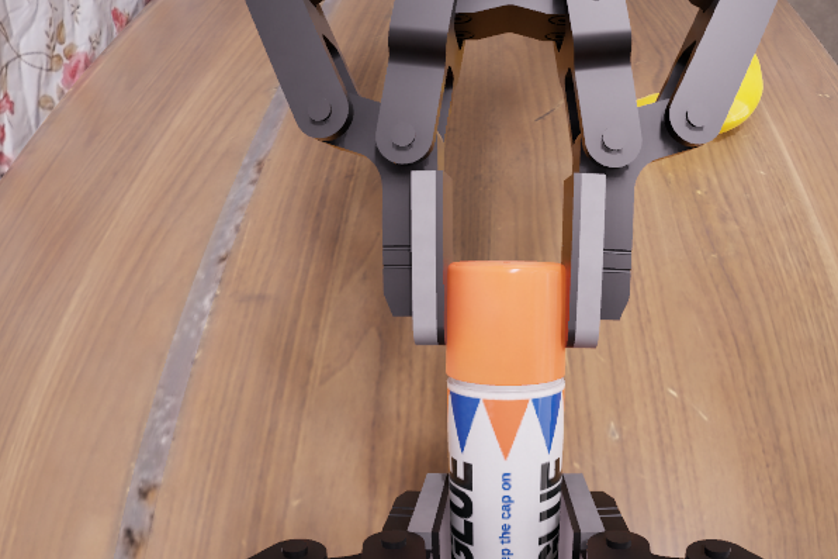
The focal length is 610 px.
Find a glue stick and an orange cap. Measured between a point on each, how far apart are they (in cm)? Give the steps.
Glue stick: at (523, 538), depth ≈ 13.2 cm
Orange cap: at (482, 313), depth ≈ 12.4 cm
Difference in the image plane ≈ 5.1 cm
Depth difference = 13.2 − 12.4 = 0.8 cm
Straight-line distance = √(difference in the image plane² + depth difference²) = √(5.1² + 0.8²) = 5.2 cm
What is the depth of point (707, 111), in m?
0.114
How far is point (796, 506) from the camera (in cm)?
23.6
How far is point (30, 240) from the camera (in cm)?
34.4
